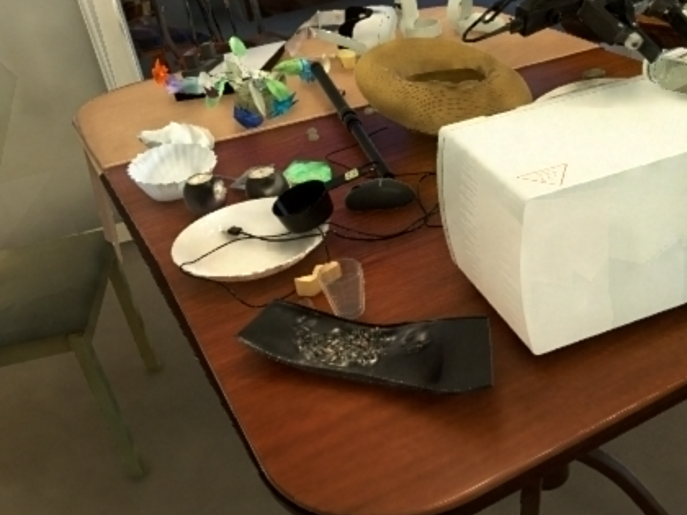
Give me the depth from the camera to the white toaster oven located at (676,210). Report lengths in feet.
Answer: 2.7 ft
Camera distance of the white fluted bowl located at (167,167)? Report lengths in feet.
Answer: 4.9 ft
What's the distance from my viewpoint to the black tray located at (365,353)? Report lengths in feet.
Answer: 3.1 ft
